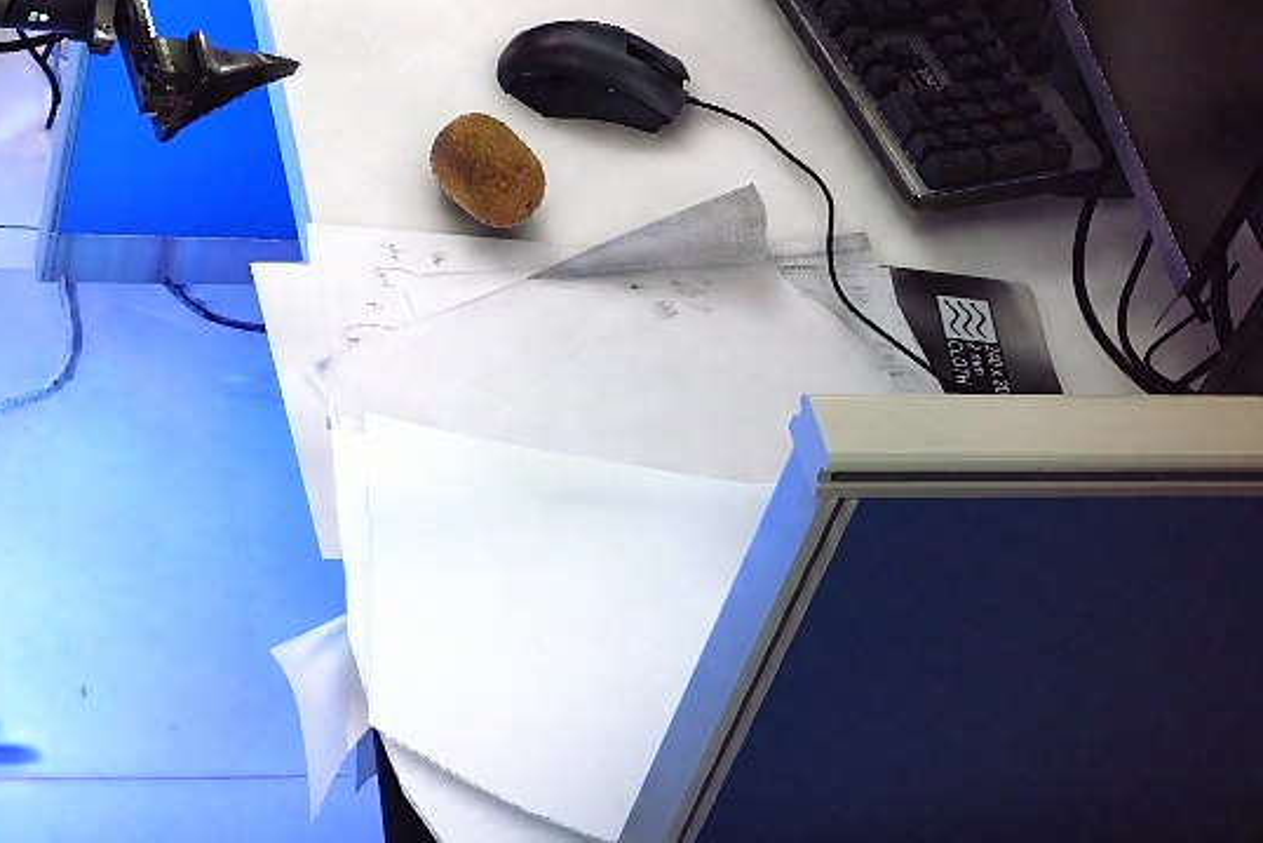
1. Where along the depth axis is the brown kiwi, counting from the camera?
About 1.65 m from the camera.
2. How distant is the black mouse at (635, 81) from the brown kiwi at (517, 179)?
0.14 m
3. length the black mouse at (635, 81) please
About 0.11 m, I think.
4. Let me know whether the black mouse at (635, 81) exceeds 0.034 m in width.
Yes.
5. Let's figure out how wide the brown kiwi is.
Probably around 0.07 m.
